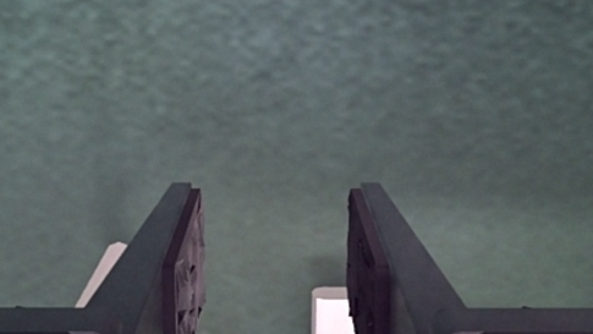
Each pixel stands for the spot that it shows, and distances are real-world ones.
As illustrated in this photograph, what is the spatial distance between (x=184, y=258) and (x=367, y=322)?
30 millimetres

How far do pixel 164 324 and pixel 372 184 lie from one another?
0.057 meters

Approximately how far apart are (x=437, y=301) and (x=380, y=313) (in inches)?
0.65

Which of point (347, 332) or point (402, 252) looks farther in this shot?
point (347, 332)

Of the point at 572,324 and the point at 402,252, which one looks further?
the point at 402,252

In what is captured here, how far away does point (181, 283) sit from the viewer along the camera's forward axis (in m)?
0.124

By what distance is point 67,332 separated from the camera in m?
0.083

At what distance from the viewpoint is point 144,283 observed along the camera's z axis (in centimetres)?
11.2

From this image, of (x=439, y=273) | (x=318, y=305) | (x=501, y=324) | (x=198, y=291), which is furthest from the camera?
(x=318, y=305)

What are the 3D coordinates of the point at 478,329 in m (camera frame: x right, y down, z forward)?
(0.018, 0.016, 0.085)

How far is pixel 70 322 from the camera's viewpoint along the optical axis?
0.280ft

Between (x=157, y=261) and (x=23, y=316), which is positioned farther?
(x=157, y=261)

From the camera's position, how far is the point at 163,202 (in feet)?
0.490

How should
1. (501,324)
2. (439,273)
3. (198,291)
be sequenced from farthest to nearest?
(198,291)
(439,273)
(501,324)

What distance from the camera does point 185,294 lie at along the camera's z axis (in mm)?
131

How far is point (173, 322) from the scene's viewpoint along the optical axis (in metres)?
0.122

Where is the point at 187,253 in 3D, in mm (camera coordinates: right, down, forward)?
(-18, 14, 135)

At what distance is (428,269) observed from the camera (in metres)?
0.118

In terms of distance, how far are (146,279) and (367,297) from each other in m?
0.036

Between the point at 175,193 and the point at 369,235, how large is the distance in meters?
0.040

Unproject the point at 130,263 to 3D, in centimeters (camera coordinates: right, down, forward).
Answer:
(-2.4, 1.4, 11.9)

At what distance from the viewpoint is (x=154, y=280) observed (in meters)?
0.114

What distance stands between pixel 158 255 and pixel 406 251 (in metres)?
0.037
